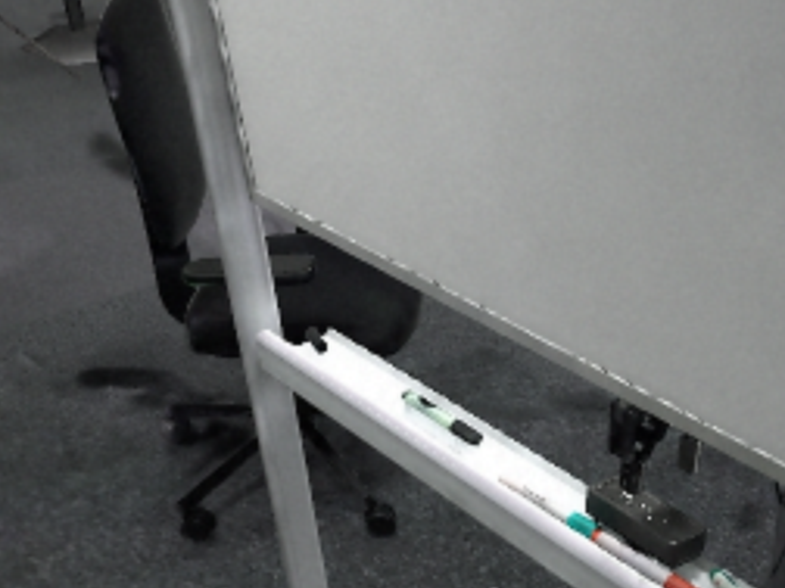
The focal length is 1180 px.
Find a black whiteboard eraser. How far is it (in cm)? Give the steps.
Location: (671, 527)
Edges: (588, 485), (700, 555)
Apparent size = sqrt((700 - 588)^2 + (555 - 485)^2) = 132 px
True size ≈ 13.4 cm
Depth = focal length * true size / apparent size = 1180 * 13.4 / 132 = 119.8 cm
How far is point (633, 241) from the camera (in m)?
0.928
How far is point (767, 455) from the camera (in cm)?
91.1
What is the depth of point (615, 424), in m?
1.089
